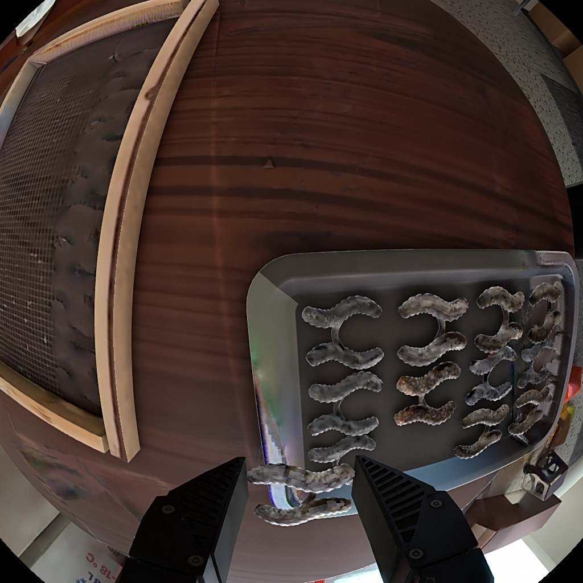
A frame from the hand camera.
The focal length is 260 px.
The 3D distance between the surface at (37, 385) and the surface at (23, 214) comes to 172 millimeters.
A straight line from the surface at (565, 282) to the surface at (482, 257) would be 134 millimeters long.
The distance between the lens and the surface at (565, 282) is 153 millimeters.
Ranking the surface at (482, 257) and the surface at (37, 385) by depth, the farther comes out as the surface at (37, 385).
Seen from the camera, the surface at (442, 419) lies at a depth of 154 millimeters.
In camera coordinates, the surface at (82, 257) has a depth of 158 millimeters.
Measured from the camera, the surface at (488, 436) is 156 millimeters away.
